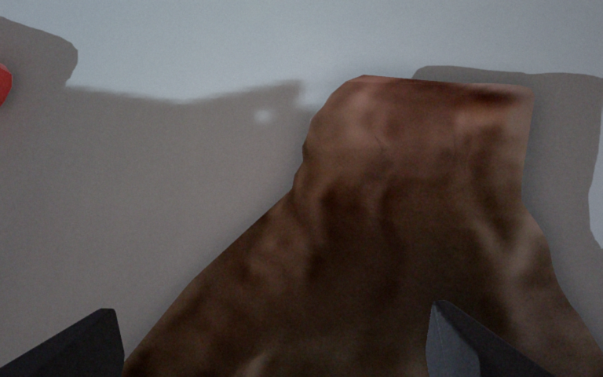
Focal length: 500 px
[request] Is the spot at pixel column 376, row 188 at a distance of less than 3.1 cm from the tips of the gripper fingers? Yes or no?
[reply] no
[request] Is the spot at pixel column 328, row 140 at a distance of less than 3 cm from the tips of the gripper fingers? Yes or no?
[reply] no
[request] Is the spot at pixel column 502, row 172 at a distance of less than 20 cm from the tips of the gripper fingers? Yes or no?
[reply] yes
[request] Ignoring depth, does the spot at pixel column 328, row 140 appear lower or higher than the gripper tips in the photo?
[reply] higher
